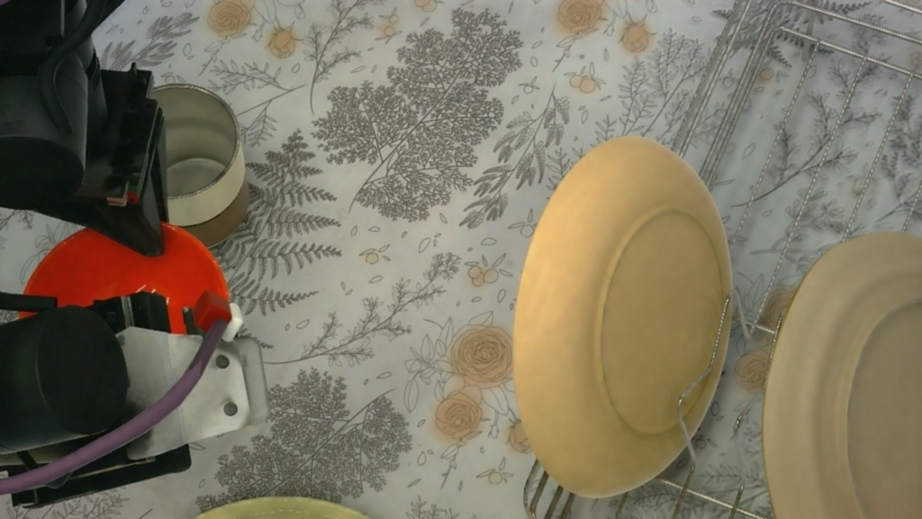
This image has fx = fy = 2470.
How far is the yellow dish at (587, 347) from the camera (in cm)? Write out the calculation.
True span ≈ 19.2 cm
Opposite edges: (565, 489), (665, 146)
Span in the image = √((665 − 565)² + (489 − 146)²) = 357 px
Depth = focal length × true span ÷ span in the image = 2470 × 19.2 ÷ 357 = 132.8 cm
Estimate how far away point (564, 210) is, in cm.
127.9
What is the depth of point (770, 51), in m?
1.53
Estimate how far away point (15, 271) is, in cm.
149.1
